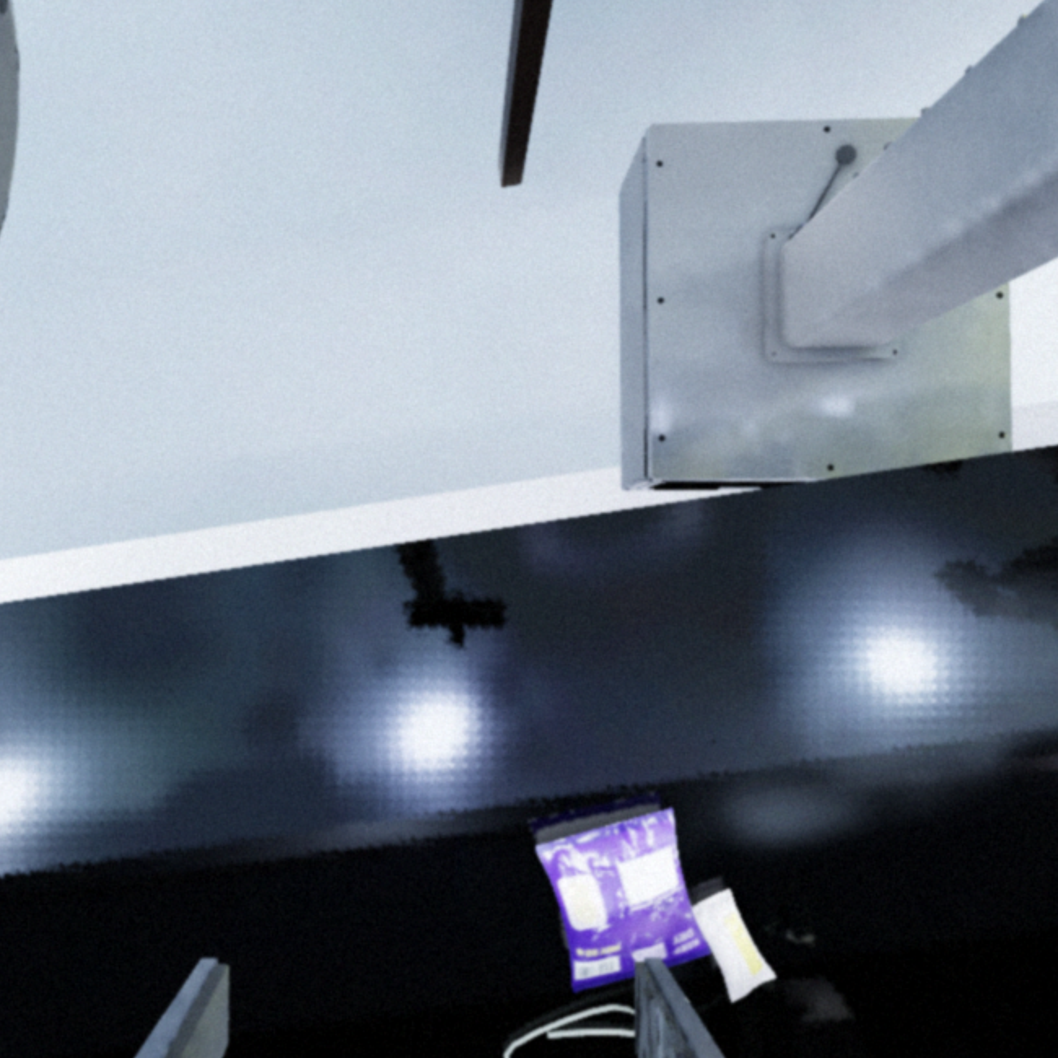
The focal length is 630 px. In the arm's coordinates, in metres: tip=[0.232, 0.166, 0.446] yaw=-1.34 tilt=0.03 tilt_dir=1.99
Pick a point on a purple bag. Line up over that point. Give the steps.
Purple bag: pixel (599, 883)
Where the gripper would land: (451, 670)
Error right in the image ≈ 0.124 m
Error up in the image ≈ -0.170 m
Image right, in the arm's axes = (cos(yaw), sin(yaw)) = (cos(-1.34), sin(-1.34)) = (0.229, -0.973)
Image up, in the arm's axes = (-sin(yaw), cos(yaw)) = (0.973, 0.229)
Move = error right × image right + error up × image up = 0.124 × (0.229, -0.973) + (-0.170) × (0.973, 0.229) = (-0.137, -0.160) m
Target = tip + move = (0.232, 0.166) + (-0.137, -0.160) = (0.095, 0.006) m
Length of the move = √((-0.137)² + (-0.160)²) = 0.211 m
Lined up before moving (within 0.02 m)? 0.211 ≥ 0.02, so no
